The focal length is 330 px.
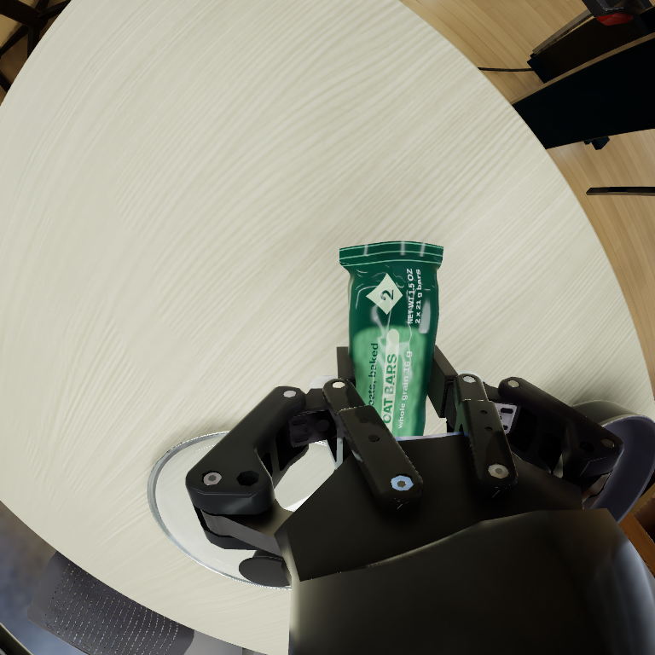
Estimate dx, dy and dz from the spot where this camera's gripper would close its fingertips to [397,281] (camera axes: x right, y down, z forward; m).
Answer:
(-0.001, -0.037, -0.033)

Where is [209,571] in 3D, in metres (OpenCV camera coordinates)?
(-0.163, 0.336, 0.349)

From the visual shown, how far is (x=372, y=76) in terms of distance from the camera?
0.18 m

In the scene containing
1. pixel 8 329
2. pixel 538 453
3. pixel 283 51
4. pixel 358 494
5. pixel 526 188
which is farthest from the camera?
pixel 8 329

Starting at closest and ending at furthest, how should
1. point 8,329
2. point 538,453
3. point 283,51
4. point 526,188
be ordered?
point 538,453 → point 283,51 → point 526,188 → point 8,329

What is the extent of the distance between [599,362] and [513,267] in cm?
15.3

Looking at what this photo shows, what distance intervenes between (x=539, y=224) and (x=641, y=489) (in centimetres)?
36.6

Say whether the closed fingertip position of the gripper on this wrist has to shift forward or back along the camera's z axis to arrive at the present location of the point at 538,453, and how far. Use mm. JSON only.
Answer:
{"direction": "back", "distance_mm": 70}

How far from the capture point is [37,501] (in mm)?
326

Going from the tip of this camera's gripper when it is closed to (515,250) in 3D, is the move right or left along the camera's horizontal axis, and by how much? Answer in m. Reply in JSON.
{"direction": "right", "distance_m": 0.109}

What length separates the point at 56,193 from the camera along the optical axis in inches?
7.66

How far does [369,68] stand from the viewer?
0.571ft

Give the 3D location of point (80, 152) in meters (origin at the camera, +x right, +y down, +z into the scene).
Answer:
(-0.196, -0.139, 0.185)

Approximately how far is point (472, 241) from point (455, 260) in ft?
0.06

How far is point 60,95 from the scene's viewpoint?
165 mm

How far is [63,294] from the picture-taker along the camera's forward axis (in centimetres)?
22.3

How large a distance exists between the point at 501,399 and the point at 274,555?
24.9 centimetres

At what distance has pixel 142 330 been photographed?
23.4 centimetres

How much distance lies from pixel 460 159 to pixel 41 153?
0.34 metres

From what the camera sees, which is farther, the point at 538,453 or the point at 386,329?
the point at 386,329

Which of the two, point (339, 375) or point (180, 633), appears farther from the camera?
point (180, 633)

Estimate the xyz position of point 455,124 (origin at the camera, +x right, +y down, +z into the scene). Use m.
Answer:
(0.088, -0.139, 0.186)

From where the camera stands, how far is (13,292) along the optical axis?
8.68 inches

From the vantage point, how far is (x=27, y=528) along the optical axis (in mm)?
856

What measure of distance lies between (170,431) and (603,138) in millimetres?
1306

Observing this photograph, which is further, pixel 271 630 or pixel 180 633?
pixel 180 633

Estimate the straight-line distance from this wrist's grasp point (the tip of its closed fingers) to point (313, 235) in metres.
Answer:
0.10
